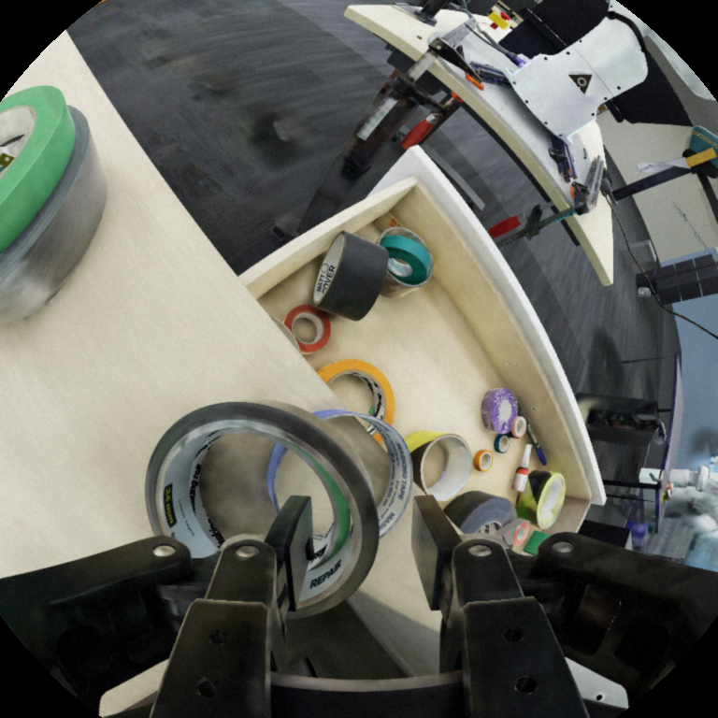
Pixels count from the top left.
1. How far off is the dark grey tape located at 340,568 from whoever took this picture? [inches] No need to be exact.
4in
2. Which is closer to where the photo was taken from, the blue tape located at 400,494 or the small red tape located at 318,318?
the blue tape
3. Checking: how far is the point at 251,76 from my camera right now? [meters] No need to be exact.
1.07m
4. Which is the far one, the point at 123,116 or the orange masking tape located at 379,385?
the point at 123,116
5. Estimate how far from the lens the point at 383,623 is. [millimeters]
125mm
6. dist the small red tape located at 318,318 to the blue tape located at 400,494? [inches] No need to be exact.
8in
